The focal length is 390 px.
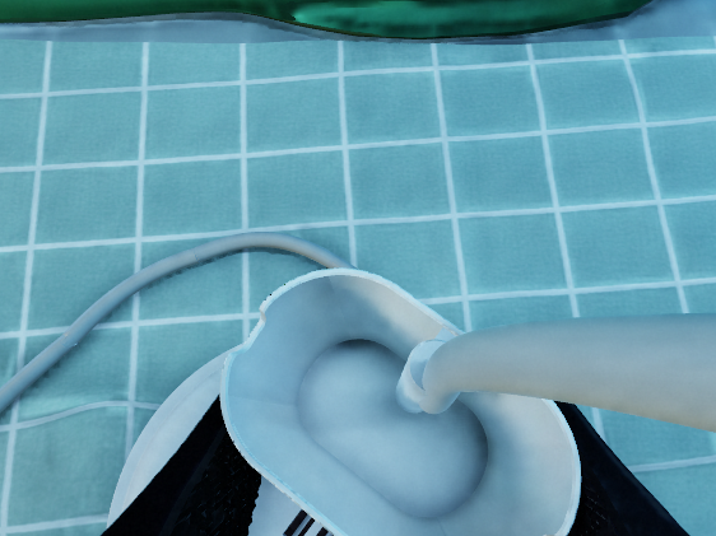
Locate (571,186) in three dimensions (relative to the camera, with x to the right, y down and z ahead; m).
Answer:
(0.099, -0.034, 0.183)

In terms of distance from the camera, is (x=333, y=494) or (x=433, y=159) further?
(x=433, y=159)

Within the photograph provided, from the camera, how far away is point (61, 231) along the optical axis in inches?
7.45

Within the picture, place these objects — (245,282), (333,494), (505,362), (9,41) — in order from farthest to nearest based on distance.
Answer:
(9,41) → (245,282) → (333,494) → (505,362)

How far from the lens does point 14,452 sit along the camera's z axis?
15.4cm

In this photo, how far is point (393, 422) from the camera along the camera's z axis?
11.7cm

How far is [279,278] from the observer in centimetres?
17.5

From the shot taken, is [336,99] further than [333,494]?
Yes

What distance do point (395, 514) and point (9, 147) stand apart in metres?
0.237

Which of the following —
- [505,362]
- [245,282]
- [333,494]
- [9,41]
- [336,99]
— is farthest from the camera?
[9,41]

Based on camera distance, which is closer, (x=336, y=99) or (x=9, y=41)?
(x=336, y=99)

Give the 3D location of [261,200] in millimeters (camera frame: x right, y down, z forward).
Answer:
(-42, -27, 189)

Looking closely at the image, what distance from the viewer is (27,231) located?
0.624 ft

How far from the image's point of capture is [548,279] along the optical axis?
16.8 cm

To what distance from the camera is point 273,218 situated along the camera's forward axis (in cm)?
18.6

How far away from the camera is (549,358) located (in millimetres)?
33

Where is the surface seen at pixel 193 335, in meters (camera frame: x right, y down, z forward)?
(-0.069, 0.032, 0.168)

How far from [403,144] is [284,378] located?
13.1cm

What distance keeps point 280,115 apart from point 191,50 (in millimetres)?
58

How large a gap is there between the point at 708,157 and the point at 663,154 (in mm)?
21

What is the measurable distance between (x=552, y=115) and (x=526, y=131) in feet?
0.051

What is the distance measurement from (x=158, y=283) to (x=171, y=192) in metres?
0.043

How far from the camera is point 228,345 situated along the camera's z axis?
16.5cm
